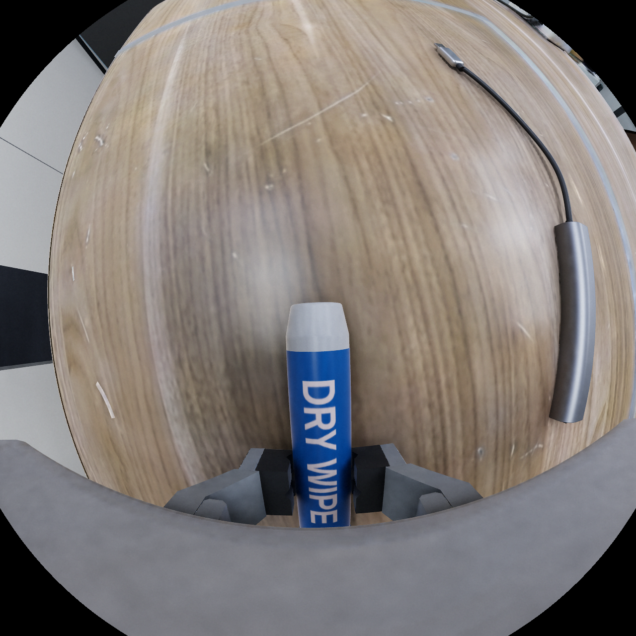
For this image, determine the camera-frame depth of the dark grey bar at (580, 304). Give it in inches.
I'd say 3.3 in.
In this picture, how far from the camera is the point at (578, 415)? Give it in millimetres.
79 mm from the camera.
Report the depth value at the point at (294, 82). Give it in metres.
0.101 m, roughly.
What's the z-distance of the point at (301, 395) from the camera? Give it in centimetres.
The camera is 6.7 cm from the point at (301, 395).
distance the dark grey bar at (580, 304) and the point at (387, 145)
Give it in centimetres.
That's roughly 13.0 cm.
